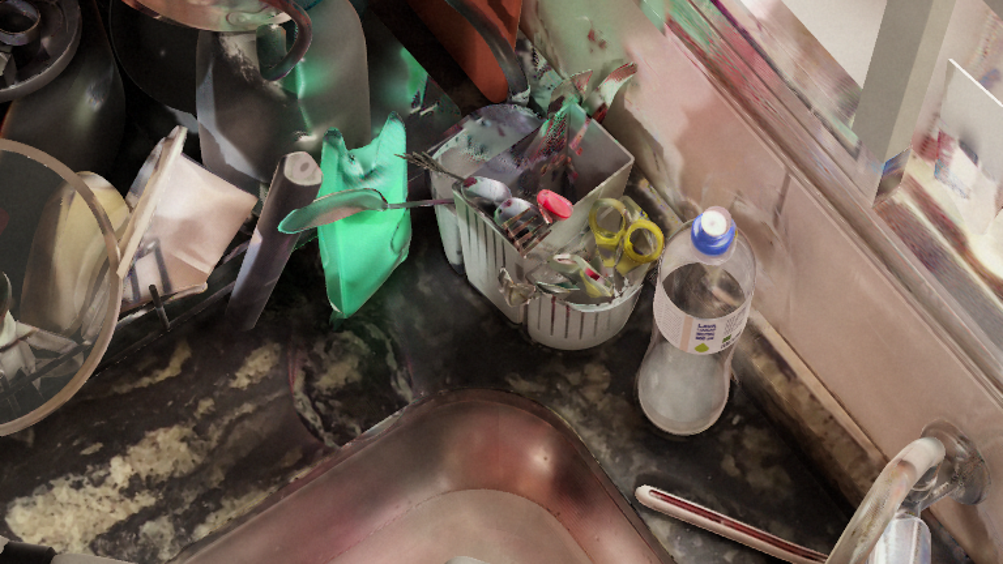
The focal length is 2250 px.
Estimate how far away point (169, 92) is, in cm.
154.6
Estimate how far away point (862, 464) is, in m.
1.42
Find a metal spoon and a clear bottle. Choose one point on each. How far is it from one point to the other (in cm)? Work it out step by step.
Metal spoon: pixel (331, 205), depth ≈ 140.3 cm
Clear bottle: pixel (703, 347), depth ≈ 136.9 cm
Gap across the image ≈ 24.5 cm
Depth gap = 140.3 − 136.9 = 3.4 cm
Straight-line distance = √(gap across the image² + depth gap²) = √(24.5² + 3.4²) = 24.7 cm
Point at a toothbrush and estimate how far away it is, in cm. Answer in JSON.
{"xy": [794, 556], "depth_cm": 143.2}
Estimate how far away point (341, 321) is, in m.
1.52
